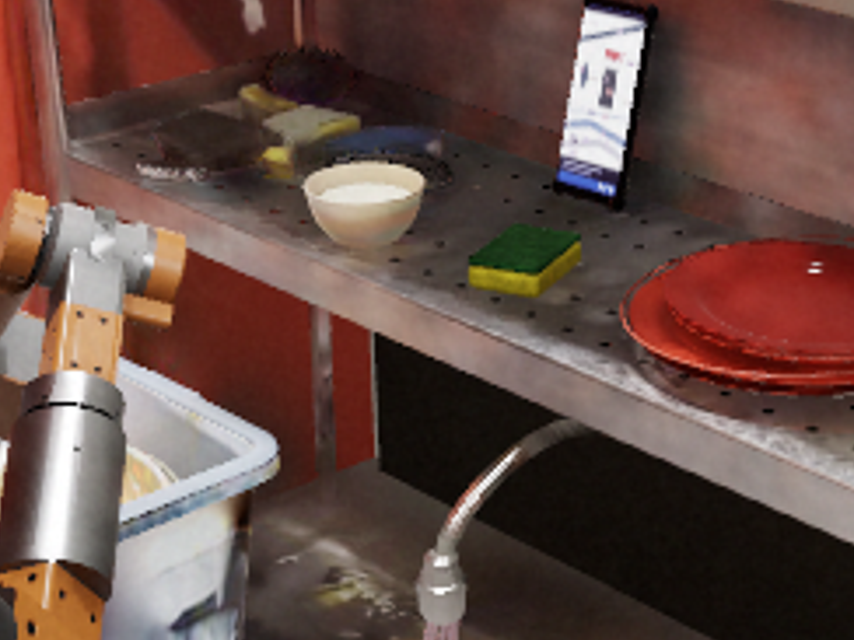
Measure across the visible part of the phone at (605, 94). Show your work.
True size ≈ 15.9 cm
Edge pixels: (588, 201), (622, 0)
Apparent size = √((622 − 588)² + (201 − 0)²) = 204 px
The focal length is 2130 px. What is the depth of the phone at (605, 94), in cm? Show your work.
Distance from the camera = focal length × true size ÷ apparent size = 2130 × 15.9 ÷ 204 = 166.0 cm
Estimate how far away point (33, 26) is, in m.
1.734
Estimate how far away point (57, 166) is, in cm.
177.1
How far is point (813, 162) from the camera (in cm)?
157.7
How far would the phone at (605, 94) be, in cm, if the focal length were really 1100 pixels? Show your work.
Distance from the camera = focal length × true size ÷ apparent size = 1100 × 15.9 ÷ 204 = 85.7 cm
